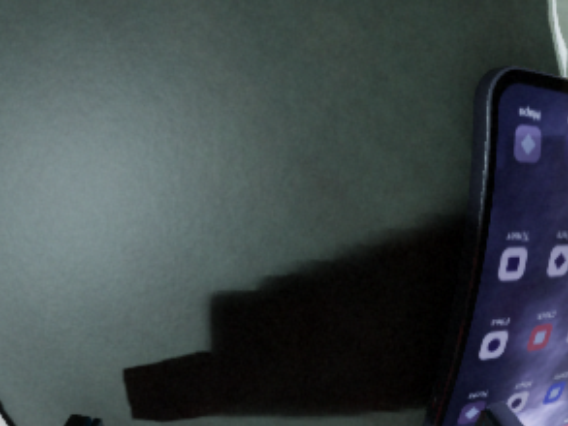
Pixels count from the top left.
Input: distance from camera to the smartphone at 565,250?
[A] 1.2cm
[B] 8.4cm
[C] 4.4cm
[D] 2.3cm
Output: B
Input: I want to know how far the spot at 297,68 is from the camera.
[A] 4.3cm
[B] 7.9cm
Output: B
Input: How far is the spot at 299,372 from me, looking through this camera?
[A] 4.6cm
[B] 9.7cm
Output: B
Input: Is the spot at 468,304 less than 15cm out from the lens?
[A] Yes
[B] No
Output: A
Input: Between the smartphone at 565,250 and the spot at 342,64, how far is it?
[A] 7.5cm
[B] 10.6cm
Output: A
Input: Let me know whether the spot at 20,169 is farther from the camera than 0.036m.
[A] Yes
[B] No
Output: A
